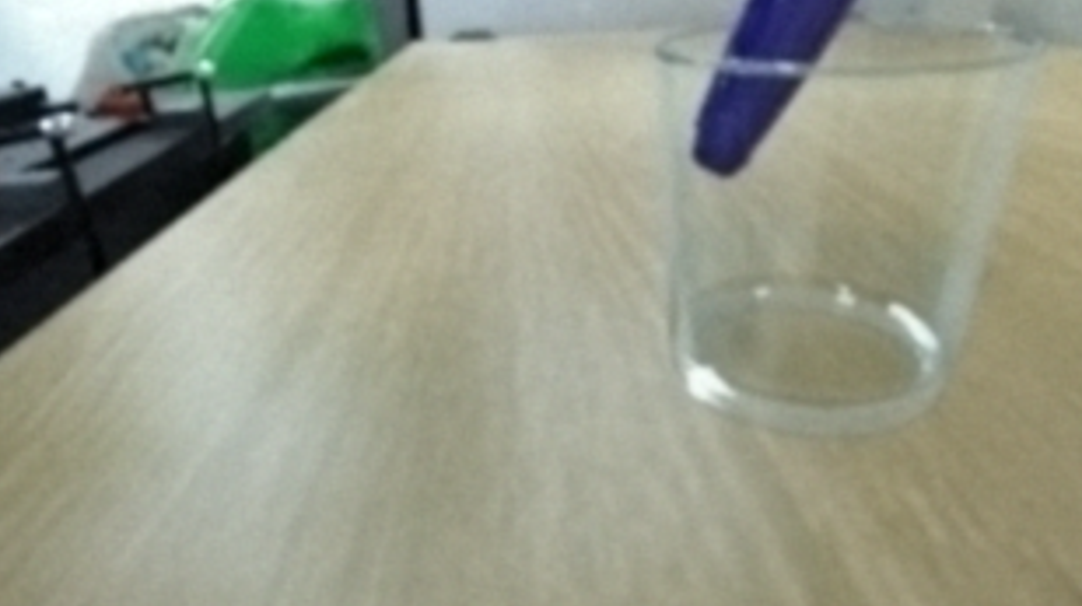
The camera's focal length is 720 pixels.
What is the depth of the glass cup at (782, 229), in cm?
15.3
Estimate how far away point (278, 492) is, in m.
0.163
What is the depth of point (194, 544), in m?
0.149
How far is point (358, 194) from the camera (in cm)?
37.2
